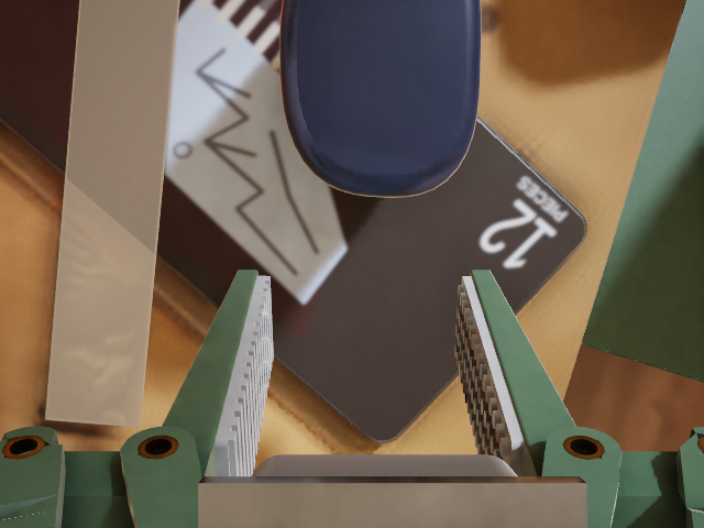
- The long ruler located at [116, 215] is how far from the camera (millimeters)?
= 262
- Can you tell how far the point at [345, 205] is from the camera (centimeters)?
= 26.3
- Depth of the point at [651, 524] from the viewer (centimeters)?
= 12.4
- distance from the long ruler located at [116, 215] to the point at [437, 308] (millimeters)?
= 104
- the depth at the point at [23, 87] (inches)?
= 10.1
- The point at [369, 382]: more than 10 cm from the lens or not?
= Yes
